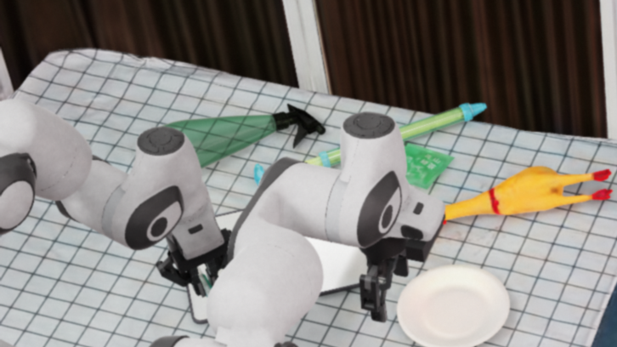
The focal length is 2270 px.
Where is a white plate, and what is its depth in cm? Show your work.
Location: (445, 321)
Edges: (397, 307), (509, 307)
Apparent size = 509 − 397 = 112 px
Real size ≈ 17.8 cm
Distance = focal length × real size ÷ apparent size = 2270 × 17.8 ÷ 112 = 360.8 cm
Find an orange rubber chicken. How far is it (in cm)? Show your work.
Location: (537, 195)
Edges: (523, 170), (529, 212)
Apparent size = √((529 − 523)² + (212 − 170)²) = 42 px
Real size ≈ 6.9 cm
Distance = focal length × real size ÷ apparent size = 2270 × 6.9 ÷ 42 = 372.9 cm
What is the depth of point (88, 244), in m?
3.762
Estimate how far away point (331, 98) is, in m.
3.946
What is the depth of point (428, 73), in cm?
432.3
